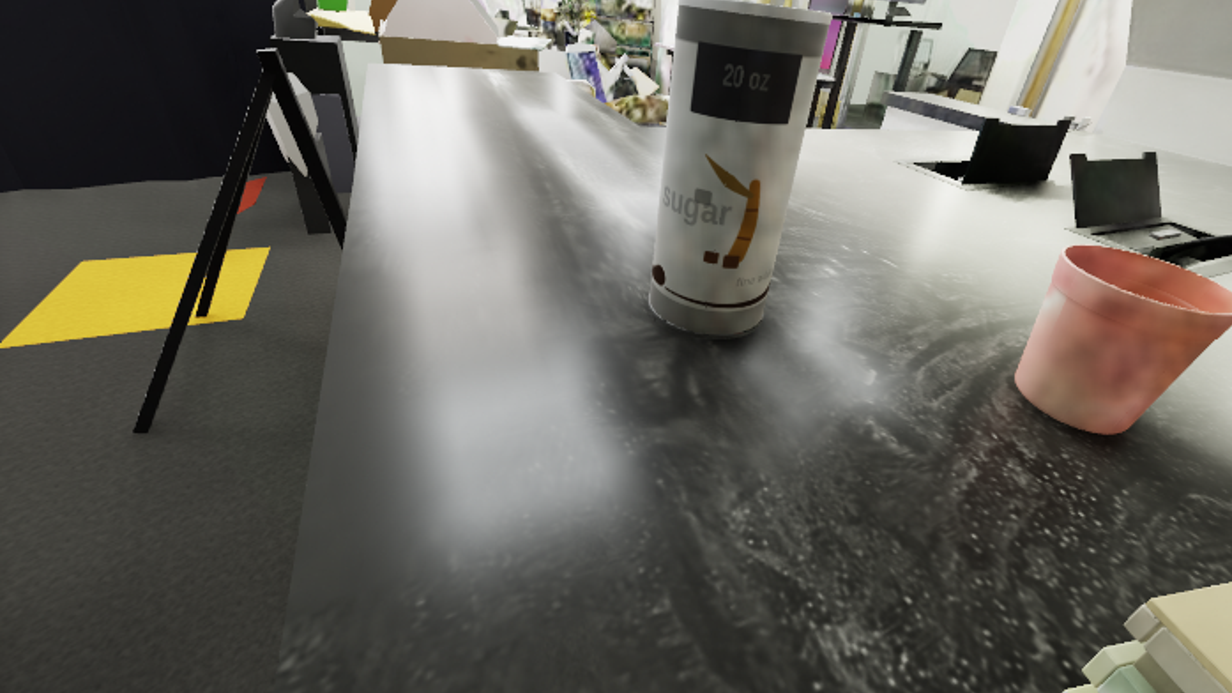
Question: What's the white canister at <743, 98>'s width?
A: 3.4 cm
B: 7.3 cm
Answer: B

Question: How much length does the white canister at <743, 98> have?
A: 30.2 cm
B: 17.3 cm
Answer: B

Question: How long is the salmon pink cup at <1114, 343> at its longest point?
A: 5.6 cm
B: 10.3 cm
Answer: B

